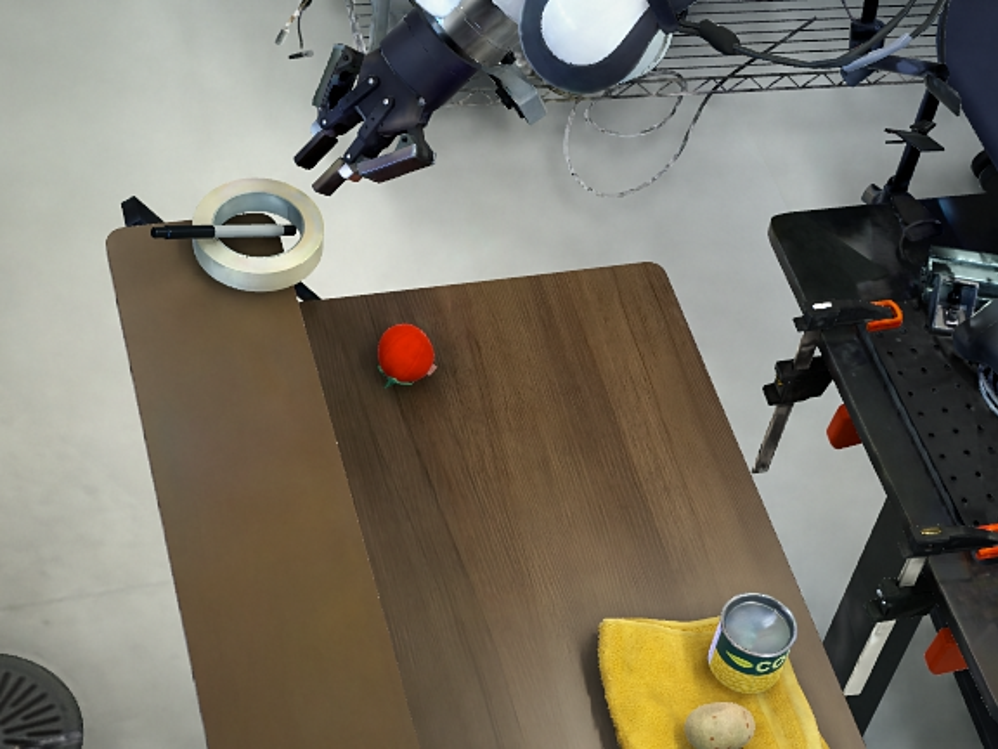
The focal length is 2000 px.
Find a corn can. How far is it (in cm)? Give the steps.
Position in the image: (749, 623)
Endpoints: (730, 688), (771, 596)
Size in pixels = √((771 − 730)² + (688 − 596)²) = 101 px
Actual size ≈ 8.4 cm
Depth = focal length × actual size / size in pixels = 2000 × 8.4 / 101 = 166.3 cm
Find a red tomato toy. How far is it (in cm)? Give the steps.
Position in the image: (413, 363)
Endpoints: (401, 324), (409, 384)
Size in pixels = √((409 − 401)² + (384 − 324)²) = 61 px
Actual size ≈ 5.6 cm
Depth = focal length × actual size / size in pixels = 2000 × 5.6 / 61 = 183.6 cm
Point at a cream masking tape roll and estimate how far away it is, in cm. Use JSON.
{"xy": [271, 201], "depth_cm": 176.8}
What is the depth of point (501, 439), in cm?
183.0
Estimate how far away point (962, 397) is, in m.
1.86
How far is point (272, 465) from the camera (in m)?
1.61
